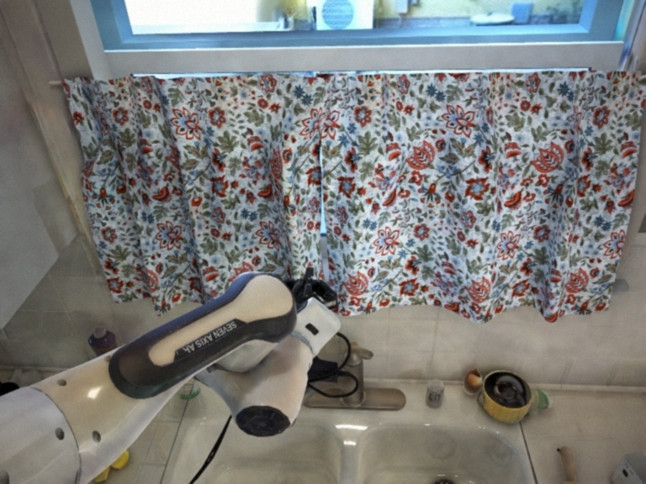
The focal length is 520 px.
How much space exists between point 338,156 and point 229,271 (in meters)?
0.330

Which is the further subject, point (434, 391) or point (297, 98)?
point (434, 391)

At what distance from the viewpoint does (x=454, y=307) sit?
1.071 m

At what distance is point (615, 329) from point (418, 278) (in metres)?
0.490

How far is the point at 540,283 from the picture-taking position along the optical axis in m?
1.043

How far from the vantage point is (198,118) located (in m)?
0.891

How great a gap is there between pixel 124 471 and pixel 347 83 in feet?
3.194

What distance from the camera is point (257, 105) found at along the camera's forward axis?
0.877m

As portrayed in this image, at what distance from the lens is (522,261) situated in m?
1.026

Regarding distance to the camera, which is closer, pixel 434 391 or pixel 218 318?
pixel 218 318

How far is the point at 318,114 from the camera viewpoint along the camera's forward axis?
2.844ft

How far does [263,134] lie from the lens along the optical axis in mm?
913

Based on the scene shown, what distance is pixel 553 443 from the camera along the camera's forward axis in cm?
118.3

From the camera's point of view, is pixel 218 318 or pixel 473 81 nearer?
pixel 218 318

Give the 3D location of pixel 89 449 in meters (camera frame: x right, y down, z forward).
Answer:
(-0.213, 0.190, 0.471)

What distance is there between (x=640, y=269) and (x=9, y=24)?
49.17 inches

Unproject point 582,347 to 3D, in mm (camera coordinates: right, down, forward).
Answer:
(609, 248, 1213)
